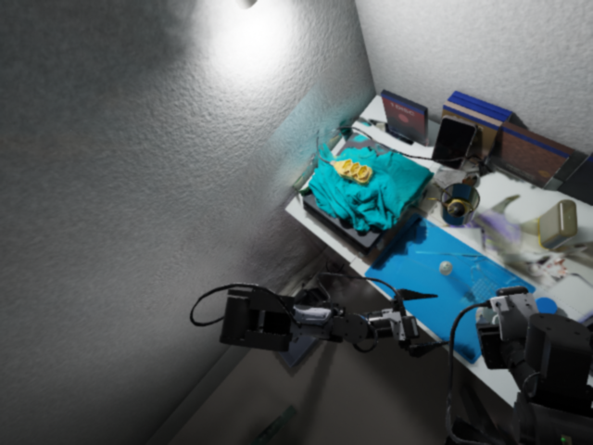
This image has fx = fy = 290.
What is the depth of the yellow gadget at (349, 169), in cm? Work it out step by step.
Actual span ≈ 12.2 cm
Opposite edges: (330, 161), (370, 178)
Apparent span = √((370 − 330)² + (178 − 161)²) = 43 px
Distance = focal length × actual span ÷ apparent span = 290 × 12.2 ÷ 43 = 82.3 cm
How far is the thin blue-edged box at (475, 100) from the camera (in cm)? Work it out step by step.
Actual span ≈ 13.6 cm
Opposite edges: (455, 91), (510, 116)
Apparent span = √((510 − 455)² + (116 − 91)²) = 60 px
Distance = focal length × actual span ÷ apparent span = 290 × 13.6 ÷ 60 = 65.7 cm
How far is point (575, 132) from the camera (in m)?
0.556
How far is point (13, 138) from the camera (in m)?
0.427
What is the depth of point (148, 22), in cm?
45.0
